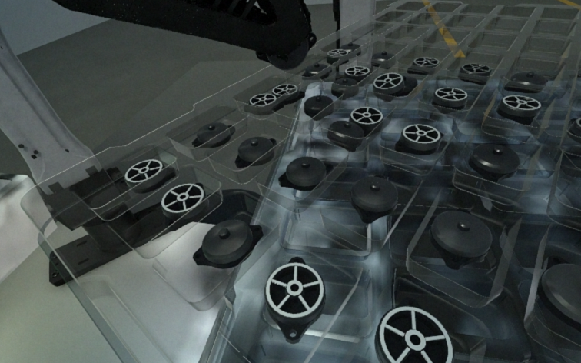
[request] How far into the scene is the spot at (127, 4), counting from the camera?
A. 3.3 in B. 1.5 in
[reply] A
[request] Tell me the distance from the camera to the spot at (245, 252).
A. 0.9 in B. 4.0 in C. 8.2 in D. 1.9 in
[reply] B
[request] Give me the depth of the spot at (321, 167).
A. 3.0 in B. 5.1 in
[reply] B
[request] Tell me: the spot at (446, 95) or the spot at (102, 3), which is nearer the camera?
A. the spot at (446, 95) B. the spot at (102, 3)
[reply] B
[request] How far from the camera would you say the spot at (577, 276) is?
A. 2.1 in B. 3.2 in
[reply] B
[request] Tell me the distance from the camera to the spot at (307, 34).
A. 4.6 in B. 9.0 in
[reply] A
